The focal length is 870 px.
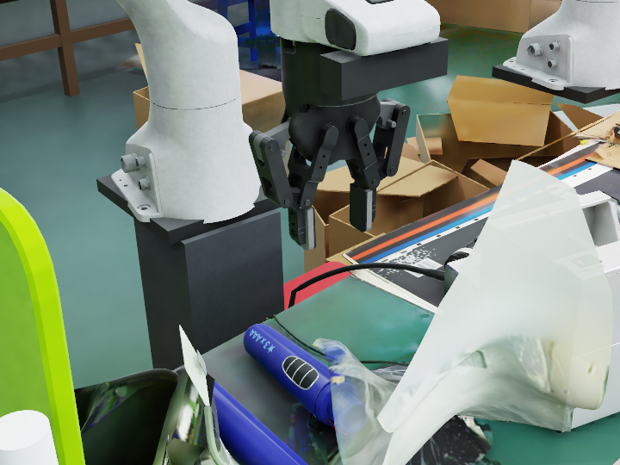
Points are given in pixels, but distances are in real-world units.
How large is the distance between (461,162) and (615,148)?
4.439ft

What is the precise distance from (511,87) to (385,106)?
193.6cm

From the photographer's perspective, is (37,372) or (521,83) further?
(521,83)

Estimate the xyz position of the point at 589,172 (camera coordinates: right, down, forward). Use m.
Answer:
(0.374, -0.080, 1.185)

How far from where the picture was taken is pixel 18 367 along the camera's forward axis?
39.7 centimetres

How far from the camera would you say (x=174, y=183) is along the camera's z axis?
41.09 inches

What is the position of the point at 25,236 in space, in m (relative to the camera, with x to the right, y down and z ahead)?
(-0.115, 0.002, 0.348)

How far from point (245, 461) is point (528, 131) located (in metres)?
1.916

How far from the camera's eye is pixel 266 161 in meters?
0.641

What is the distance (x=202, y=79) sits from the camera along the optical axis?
0.992 meters

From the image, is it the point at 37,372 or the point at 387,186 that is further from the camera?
the point at 387,186

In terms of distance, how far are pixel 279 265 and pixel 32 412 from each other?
79.9cm

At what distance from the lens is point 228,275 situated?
1095 mm

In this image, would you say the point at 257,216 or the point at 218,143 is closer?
the point at 218,143

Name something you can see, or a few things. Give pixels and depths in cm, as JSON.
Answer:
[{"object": "translucent plastic bag", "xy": [534, 286], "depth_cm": 54.2}, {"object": "black drill cord", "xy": [354, 267], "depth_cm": 95.4}, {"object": "large blue tube", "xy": [281, 363], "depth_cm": 75.1}, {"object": "white bottle", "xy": [9, 448], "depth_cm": 32.8}]

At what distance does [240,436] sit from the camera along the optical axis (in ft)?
2.210

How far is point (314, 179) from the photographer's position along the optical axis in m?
0.664

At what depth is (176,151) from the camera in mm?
1030
